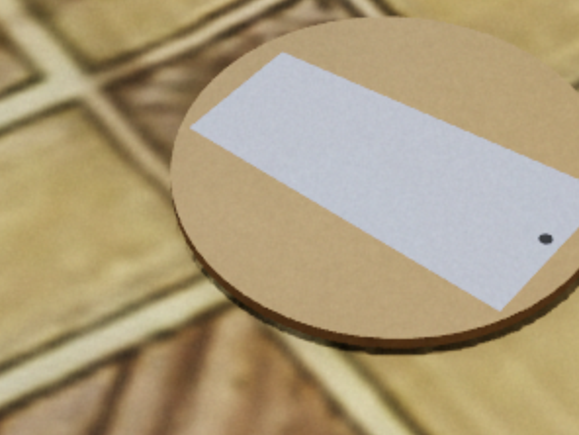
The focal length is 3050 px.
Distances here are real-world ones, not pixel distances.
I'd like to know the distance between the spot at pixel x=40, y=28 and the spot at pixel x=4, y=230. That's roughly 35 mm.
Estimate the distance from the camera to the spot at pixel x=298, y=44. I'd say 384 mm.
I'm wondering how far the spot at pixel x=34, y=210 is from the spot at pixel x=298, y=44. It's about 41 mm.
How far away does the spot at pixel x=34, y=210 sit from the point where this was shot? The spot at pixel x=34, y=210 sits about 368 mm away.
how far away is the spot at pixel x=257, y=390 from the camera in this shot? About 349 mm.
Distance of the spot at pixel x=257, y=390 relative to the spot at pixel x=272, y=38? The distance is about 58 mm.
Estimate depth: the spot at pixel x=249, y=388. The camera is 349 mm from the spot at pixel x=249, y=388.
